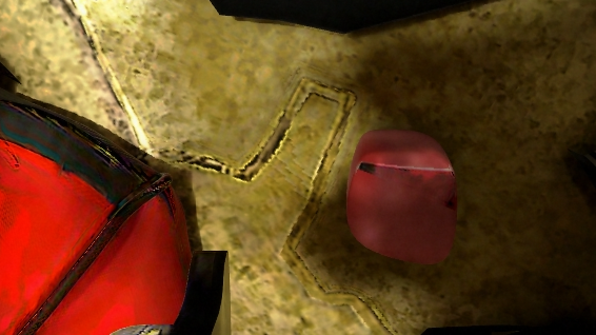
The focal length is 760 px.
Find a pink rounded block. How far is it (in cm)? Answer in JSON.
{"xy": [417, 218], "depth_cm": 30.1}
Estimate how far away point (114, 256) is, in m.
0.32
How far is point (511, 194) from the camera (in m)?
0.35
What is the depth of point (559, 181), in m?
0.34
